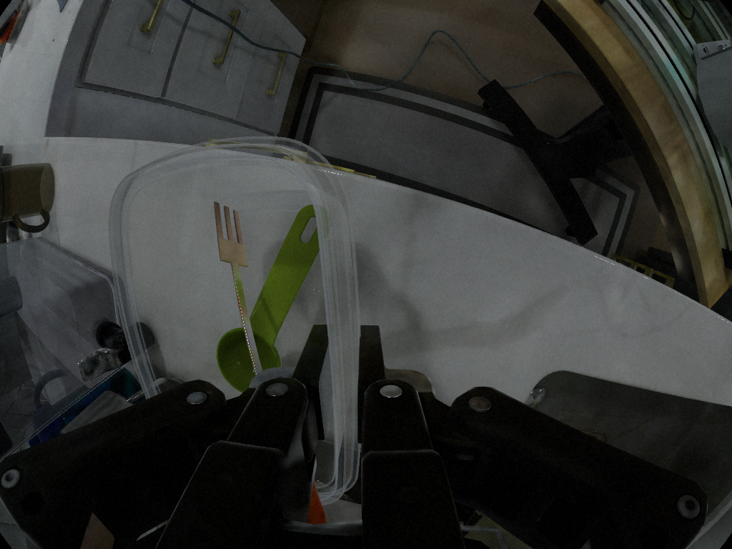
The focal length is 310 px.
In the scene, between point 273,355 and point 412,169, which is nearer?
point 273,355

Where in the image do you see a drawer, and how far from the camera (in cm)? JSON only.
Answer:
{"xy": [123, 37], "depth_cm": 29.1}

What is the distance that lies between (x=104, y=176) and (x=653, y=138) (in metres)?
0.671

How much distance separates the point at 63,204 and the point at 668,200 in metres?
0.856

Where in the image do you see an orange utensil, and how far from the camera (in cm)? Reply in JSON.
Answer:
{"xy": [231, 250], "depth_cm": 14.1}

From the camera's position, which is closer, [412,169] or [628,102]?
[628,102]

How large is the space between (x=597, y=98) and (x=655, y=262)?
0.667 m

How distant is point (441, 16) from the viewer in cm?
86.1

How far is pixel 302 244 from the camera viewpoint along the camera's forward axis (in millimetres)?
149

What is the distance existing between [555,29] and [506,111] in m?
0.548

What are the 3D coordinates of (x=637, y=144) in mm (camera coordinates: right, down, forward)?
(419, -200, 316)

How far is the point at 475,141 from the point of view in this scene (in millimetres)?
964

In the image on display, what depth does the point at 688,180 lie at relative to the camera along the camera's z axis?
261 millimetres

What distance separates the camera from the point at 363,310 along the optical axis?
0.651 feet

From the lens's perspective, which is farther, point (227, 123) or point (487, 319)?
point (227, 123)

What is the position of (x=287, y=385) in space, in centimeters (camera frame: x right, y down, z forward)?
(-1.7, 2.4, 6.3)

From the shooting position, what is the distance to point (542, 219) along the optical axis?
0.982 meters

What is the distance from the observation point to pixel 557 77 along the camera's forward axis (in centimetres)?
83.6

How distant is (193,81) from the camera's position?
50.2 cm

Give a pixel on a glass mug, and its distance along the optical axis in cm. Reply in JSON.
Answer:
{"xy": [27, 196], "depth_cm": 20.3}
